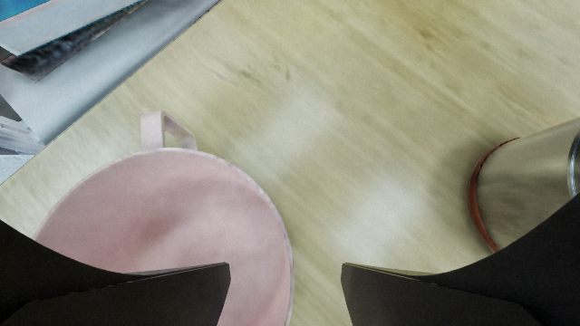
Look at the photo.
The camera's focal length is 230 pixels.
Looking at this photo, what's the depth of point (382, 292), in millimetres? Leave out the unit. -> 66
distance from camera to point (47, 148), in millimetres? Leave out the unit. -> 208
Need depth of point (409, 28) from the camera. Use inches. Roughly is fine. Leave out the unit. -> 9
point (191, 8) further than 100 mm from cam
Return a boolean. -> true
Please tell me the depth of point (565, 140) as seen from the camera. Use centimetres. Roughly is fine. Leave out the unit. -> 13
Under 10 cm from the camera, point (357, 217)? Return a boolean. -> false
